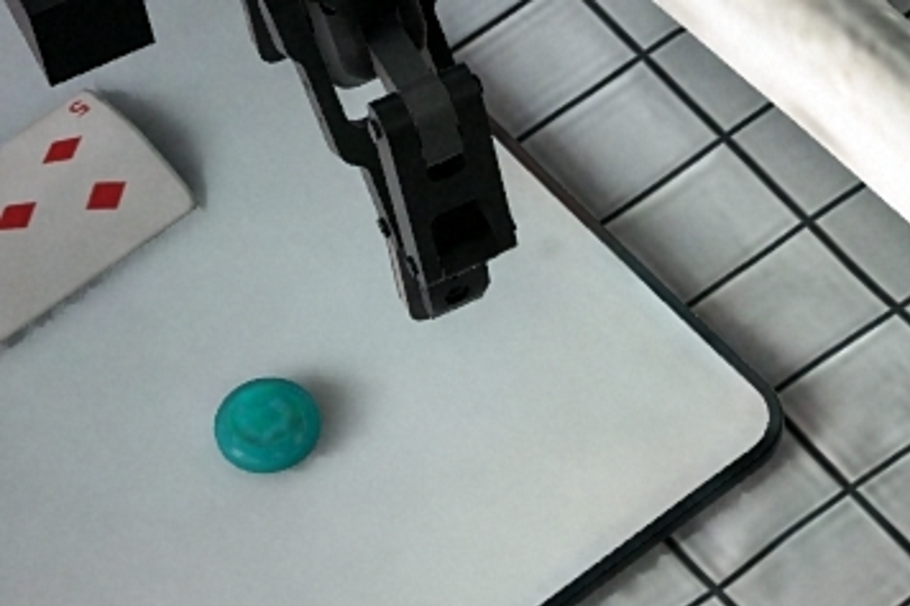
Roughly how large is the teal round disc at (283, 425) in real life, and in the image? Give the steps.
Real size ≈ 2.9 cm
Opposite edges: (214, 425), (321, 425)
Size in pixels = 321 - 214 = 107 px
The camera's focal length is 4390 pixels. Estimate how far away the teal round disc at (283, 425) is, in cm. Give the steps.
Distance = focal length × real size / size in pixels = 4390 × 2.9 / 107 = 119.0 cm
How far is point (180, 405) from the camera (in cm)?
120.7
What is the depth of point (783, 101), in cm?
123.4
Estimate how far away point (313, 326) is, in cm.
121.9
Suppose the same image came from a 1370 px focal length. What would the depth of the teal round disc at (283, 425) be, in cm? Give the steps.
Distance = focal length × real size / size in pixels = 1370 × 2.9 / 107 = 37.1 cm
